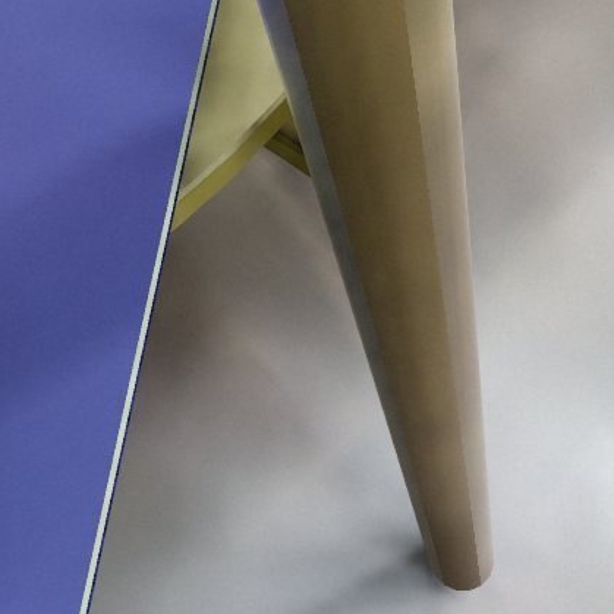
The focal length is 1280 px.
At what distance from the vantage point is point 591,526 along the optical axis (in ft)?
1.762

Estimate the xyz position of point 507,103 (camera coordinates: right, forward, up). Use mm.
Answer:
(93, 600, 94)

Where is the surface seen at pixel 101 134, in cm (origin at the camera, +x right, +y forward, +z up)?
(-4.2, 26.1, 3.5)

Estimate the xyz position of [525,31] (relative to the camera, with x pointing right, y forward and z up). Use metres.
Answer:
(0.103, 0.614, 0.130)

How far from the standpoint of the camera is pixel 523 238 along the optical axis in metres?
0.578

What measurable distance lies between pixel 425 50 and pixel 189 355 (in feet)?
1.096

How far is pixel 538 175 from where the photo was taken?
589 mm

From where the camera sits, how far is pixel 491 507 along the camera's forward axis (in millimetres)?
537

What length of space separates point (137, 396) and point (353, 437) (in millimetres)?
94

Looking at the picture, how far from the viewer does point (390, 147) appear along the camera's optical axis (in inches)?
9.88

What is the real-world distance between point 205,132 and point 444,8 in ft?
0.215

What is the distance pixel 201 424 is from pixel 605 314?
0.602 feet

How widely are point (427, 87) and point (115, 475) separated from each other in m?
0.096

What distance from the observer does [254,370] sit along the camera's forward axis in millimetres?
552

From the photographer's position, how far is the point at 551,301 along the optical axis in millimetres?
569

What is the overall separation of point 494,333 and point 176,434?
0.476 ft

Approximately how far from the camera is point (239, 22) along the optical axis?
11.24 inches

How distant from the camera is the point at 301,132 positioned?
260 mm
